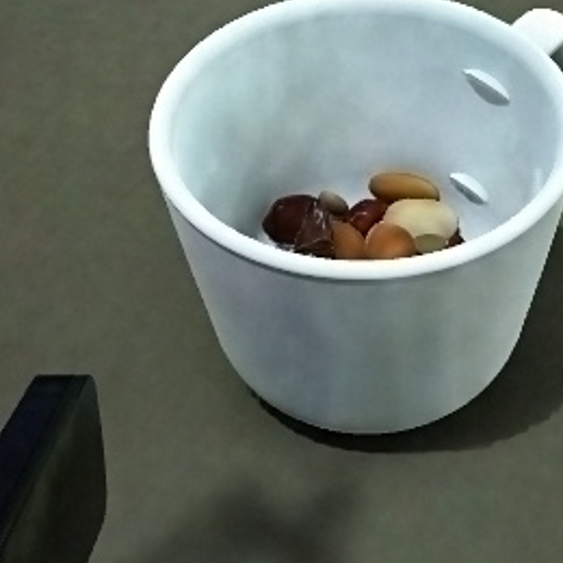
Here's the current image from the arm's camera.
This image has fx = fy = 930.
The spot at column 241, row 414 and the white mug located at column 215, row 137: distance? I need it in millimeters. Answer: 68 mm
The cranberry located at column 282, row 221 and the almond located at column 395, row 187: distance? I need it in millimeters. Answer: 32 mm
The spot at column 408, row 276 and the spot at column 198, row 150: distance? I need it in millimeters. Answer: 74 mm
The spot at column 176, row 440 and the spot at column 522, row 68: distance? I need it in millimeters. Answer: 120 mm
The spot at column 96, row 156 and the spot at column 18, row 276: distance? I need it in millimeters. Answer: 50 mm
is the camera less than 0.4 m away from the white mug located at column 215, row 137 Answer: yes
